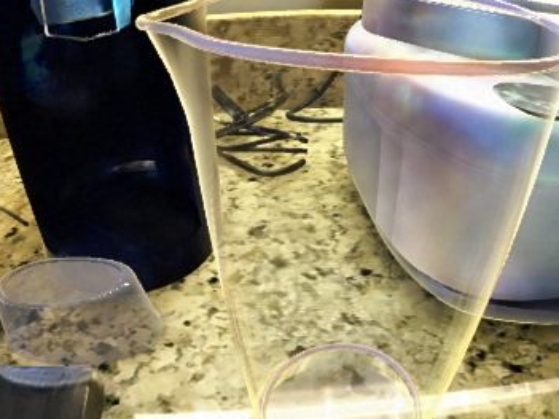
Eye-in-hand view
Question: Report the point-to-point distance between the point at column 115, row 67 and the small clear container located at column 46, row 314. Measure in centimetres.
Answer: 16.4 centimeters

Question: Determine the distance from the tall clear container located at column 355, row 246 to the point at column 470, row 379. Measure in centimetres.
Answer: 17.6 centimeters

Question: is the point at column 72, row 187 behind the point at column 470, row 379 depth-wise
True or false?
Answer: true

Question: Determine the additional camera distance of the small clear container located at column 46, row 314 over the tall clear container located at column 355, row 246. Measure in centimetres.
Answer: 13.9 centimeters

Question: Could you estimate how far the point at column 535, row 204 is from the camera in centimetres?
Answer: 20.7 centimeters

